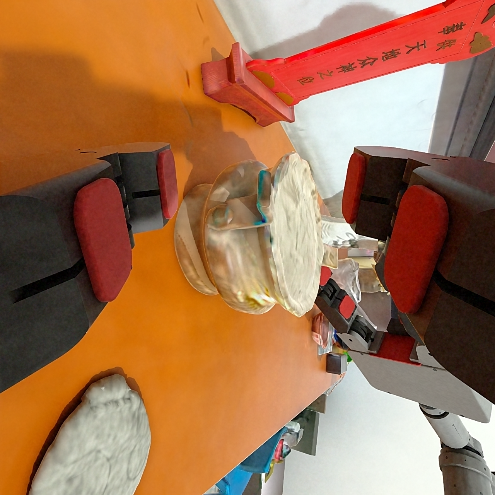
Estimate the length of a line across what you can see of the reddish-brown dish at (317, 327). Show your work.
Actual span ≈ 8.3 cm
Opposite edges: (320, 312), (320, 345)
Apparent span = 345 − 312 = 33 px
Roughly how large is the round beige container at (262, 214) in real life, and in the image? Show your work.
Actual span ≈ 13.5 cm
Opposite edges: (227, 166), (274, 304)
Apparent span = √((274 − 227)² + (304 − 166)²) = 146 px
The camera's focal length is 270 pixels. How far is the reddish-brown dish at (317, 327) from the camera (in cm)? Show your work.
Depth = focal length × actual span ÷ apparent span = 270 × 8.3 ÷ 33 = 67.9 cm
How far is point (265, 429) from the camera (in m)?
0.442
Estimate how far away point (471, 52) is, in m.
0.310
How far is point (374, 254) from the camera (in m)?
0.723
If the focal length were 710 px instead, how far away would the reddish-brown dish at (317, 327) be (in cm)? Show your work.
Depth = focal length × actual span ÷ apparent span = 710 × 8.3 ÷ 33 = 178.6 cm
